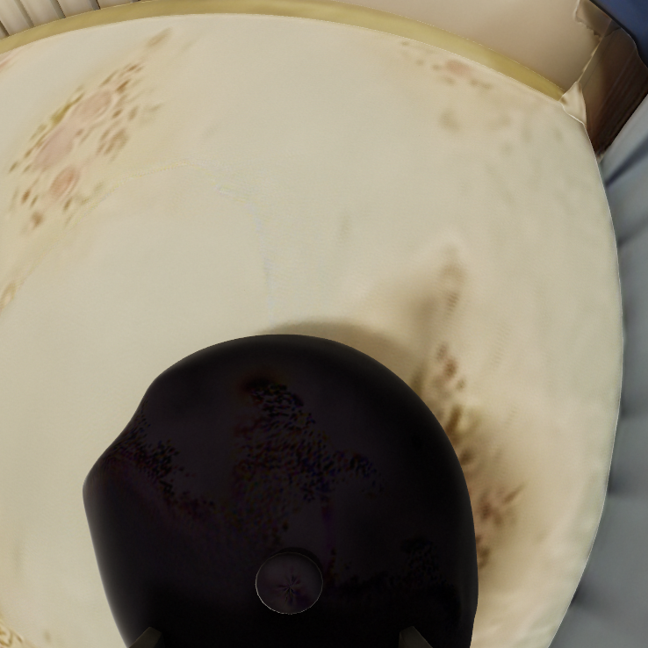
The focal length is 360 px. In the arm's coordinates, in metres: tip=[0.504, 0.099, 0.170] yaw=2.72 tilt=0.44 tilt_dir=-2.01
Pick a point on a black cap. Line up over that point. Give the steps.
Black cap: at (321, 457)
Spot straight below the gripper: (285, 535)
Error right in the picture ~ 0.011 m
Error up in the picture ~ 0.055 m
Picture right, in the arm's axes = (cos(yaw), sin(yaw)) = (cos(2.72), sin(2.72)) = (-0.912, 0.409)
Picture up, in the arm's axes = (-sin(yaw), cos(yaw)) = (-0.409, -0.912)
Move = error right * picture right + error up * picture up = 0.011 * (-0.912, 0.409) + 0.055 * (-0.409, -0.912) = (-0.033, -0.046) m
Goal = tip + move = (0.504, 0.099) + (-0.033, -0.046) = (0.471, 0.053) m
Distance to move = sqrt((-0.033)**2 + (-0.046)**2) = 0.057 m
Already lined up (within 0.02 m)? 0.057 >= 0.02, so no
